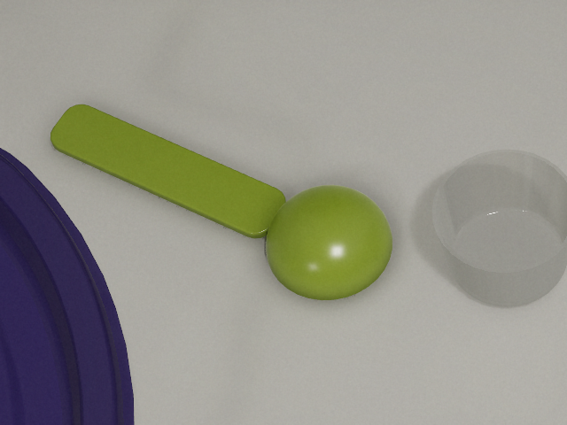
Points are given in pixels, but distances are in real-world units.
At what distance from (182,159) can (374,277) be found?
0.215 ft

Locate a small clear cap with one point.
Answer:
(496,235)

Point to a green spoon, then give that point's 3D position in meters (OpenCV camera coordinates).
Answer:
(354, 235), at (0.019, 0.006, 0.559)

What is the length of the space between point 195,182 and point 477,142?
0.078 m

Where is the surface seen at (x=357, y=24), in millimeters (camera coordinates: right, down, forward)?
(21, -54, 611)

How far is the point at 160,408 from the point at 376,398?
56 mm

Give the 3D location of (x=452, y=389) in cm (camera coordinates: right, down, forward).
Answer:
(4.3, 4.5, 54.6)

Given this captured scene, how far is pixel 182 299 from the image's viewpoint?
1.869 ft

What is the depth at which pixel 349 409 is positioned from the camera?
0.546 m

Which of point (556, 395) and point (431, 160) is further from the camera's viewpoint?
point (431, 160)

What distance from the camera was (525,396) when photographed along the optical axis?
0.542 m

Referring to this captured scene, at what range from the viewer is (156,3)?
0.624 meters

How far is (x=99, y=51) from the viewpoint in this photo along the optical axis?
617 millimetres

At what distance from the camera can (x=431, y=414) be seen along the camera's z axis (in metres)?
0.543

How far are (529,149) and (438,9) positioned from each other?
0.180 ft

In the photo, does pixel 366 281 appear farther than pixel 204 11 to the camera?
No

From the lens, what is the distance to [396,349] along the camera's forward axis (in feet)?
1.817

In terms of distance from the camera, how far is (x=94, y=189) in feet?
1.942
